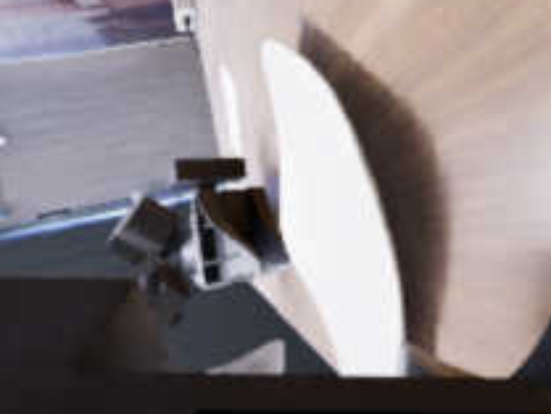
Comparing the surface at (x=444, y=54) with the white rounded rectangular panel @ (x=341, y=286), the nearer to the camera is the surface at (x=444, y=54).
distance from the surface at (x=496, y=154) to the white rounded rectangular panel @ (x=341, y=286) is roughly 219 mm
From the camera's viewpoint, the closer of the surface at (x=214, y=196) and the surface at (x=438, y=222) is the surface at (x=438, y=222).
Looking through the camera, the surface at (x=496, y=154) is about 136 mm away.
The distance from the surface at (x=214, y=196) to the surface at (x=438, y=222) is 371 mm.
